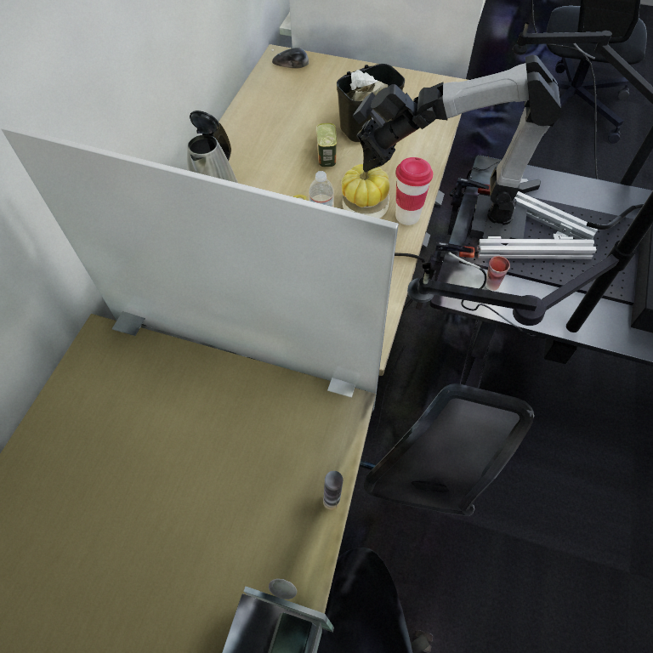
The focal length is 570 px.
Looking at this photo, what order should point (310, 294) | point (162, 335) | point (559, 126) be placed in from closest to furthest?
point (310, 294) < point (162, 335) < point (559, 126)

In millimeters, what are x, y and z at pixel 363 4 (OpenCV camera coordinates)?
(122, -1061, 1866)

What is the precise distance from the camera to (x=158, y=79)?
160.4cm

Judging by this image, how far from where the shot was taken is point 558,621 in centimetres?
171.8

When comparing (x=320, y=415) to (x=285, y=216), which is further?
(x=320, y=415)

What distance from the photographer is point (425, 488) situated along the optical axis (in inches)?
48.28

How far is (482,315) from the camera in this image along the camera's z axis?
146.0 cm

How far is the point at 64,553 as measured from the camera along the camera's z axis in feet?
3.67

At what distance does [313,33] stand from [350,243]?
1.43 meters

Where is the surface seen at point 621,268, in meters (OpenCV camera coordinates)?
(0.622, -0.123, 1.194)

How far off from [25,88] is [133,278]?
0.43 meters

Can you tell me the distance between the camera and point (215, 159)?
58.75 inches

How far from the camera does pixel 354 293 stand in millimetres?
1012

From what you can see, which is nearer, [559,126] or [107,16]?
[107,16]

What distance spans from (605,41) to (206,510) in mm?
1644

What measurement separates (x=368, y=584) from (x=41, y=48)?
4.593ft

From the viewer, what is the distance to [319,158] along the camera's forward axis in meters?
1.68
